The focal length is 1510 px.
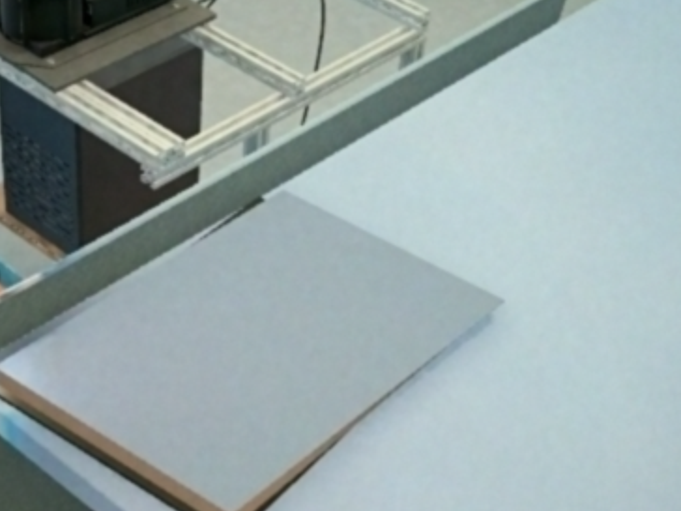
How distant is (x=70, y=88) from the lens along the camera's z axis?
152.4 cm

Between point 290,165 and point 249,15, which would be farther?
point 249,15

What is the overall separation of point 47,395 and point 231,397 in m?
0.124

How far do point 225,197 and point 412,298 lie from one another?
0.204 m

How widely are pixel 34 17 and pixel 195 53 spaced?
436 mm

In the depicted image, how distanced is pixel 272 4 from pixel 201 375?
1.935 m

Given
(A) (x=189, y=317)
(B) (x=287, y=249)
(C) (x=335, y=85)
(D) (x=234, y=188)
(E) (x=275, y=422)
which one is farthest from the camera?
(C) (x=335, y=85)

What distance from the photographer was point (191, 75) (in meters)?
1.962

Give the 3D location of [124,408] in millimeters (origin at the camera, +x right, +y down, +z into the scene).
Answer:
(-146, 104, 1017)

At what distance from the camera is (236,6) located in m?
2.883

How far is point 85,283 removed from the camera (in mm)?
1157

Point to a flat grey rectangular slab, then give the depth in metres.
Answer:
(260, 304), 1.114 metres

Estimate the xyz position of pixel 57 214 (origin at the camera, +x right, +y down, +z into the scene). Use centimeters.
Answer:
(-36.8, -5.4, 195.7)

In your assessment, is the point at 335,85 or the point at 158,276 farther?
the point at 335,85

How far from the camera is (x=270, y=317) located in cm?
110.3

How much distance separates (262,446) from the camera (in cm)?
100.1

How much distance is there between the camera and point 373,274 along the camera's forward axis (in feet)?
3.781

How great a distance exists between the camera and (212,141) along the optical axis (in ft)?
4.949
